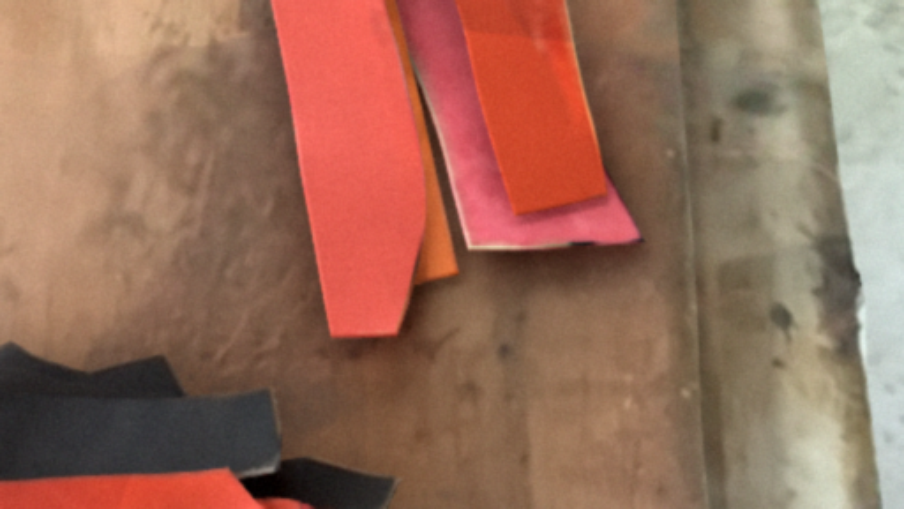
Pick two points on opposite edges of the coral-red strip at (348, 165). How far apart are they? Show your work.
Actual size: about 3.8 cm
Endpoints: (300, 174), (421, 153)
Apparent size = sqrt((421 - 300)^2 + (174 - 153)^2) = 123 px
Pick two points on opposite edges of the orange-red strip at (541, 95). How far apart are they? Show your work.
Actual size: about 3.3 cm
Endpoints: (482, 109), (584, 86)
Apparent size = sqrt((584 - 482)^2 + (109 - 86)^2) = 105 px
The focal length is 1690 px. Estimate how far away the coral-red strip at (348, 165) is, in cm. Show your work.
Depth = focal length * actual size / apparent size = 1690 * 3.8 / 123 = 52.2 cm
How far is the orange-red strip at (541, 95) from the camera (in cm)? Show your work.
Depth = focal length * actual size / apparent size = 1690 * 3.3 / 105 = 53.1 cm
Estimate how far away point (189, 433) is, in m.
0.431
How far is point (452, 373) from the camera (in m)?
0.481
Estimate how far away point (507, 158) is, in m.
0.501
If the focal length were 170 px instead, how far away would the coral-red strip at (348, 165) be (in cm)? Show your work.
Depth = focal length * actual size / apparent size = 170 * 3.8 / 123 = 5.3 cm
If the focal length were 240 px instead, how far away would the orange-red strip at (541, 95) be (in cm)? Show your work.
Depth = focal length * actual size / apparent size = 240 * 3.3 / 105 = 7.5 cm
